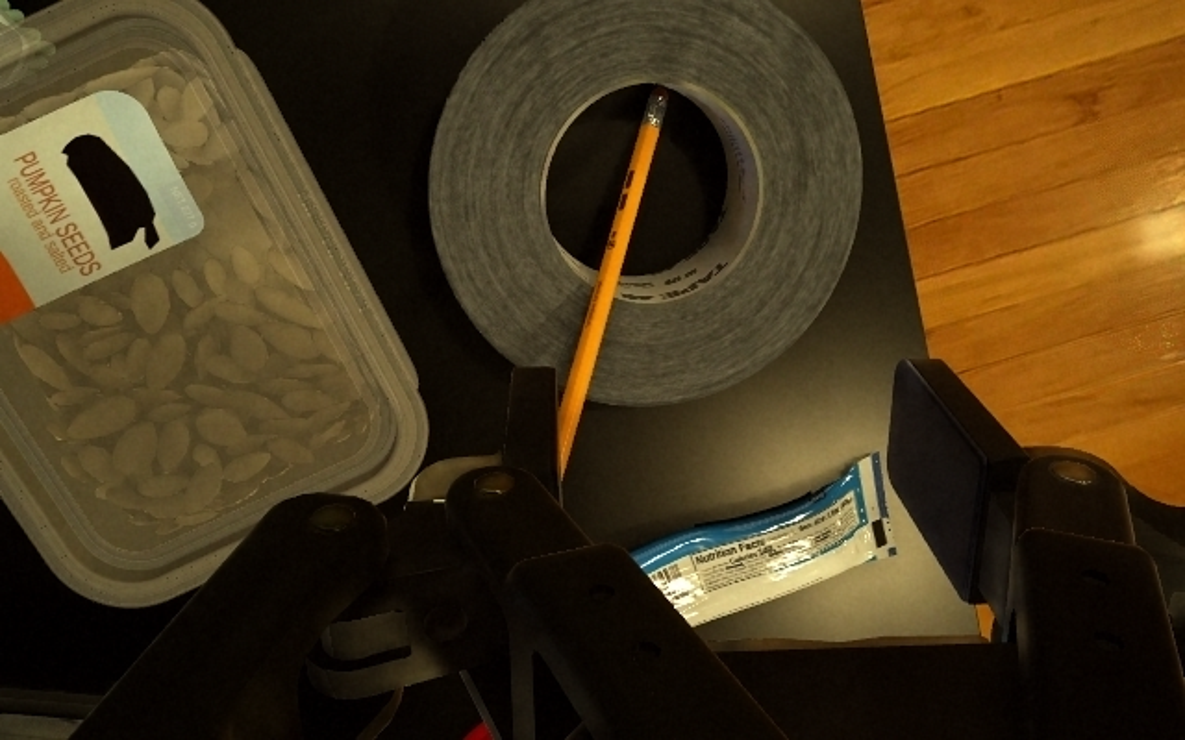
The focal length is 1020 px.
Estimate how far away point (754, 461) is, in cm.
44.6
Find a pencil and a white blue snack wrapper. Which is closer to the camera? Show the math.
Pencil: at (589, 345), depth ≈ 35.5 cm
White blue snack wrapper: at (839, 533), depth ≈ 44.5 cm
Comparison: 35.5 < 44.5
Closer: pencil
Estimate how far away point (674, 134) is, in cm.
40.4
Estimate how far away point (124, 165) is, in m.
0.322
